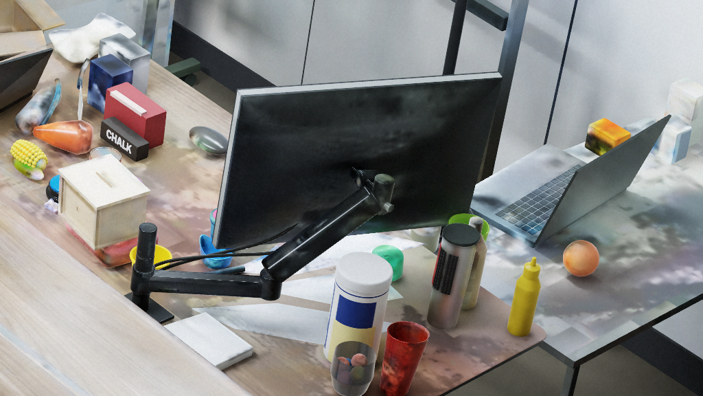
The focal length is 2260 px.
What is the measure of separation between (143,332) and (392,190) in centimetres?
55.4

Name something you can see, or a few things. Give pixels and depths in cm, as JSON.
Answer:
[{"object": "red cup", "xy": [399, 361], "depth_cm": 430.2}, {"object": "toy carrot", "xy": [80, 139], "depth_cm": 487.8}, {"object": "silver laptop", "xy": [520, 209], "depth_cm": 513.7}, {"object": "red box", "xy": [117, 100], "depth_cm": 497.6}, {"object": "wooden box", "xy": [101, 217], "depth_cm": 449.3}, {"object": "white canister", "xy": [365, 269], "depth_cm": 433.1}]

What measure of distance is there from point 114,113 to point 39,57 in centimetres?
20.4

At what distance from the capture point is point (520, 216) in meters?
5.113

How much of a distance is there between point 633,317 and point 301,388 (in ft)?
2.903

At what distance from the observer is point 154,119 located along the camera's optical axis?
4.945 metres

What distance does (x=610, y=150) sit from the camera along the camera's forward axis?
195.75 inches

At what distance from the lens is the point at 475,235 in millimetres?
4481

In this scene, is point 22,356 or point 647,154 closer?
point 22,356

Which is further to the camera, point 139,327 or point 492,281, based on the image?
point 492,281

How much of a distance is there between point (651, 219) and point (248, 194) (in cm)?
120.7

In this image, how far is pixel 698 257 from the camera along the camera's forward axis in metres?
5.102

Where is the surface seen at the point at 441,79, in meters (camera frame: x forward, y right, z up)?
(4.454, 0.177, 0.233)

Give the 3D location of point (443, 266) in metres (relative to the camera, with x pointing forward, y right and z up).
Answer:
(4.491, 0.183, -0.136)

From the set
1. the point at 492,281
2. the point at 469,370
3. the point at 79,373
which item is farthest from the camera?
the point at 492,281

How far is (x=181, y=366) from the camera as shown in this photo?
4.217 metres

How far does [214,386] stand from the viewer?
417.9 centimetres

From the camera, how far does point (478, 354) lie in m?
4.511
